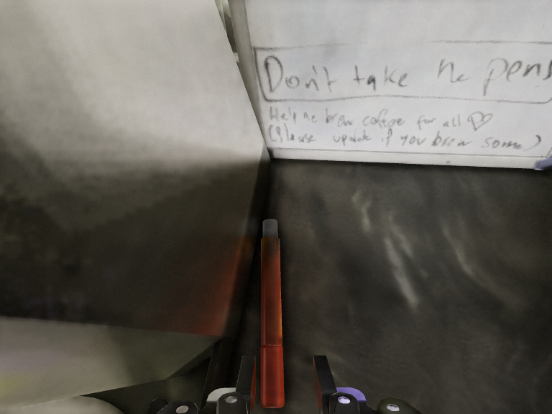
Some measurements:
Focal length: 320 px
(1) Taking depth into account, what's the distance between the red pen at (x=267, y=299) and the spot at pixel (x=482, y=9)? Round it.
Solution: about 0.26 metres
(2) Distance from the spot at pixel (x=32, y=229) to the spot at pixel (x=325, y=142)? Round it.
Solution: about 0.27 metres
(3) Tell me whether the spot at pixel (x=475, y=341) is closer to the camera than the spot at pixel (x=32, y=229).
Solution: no
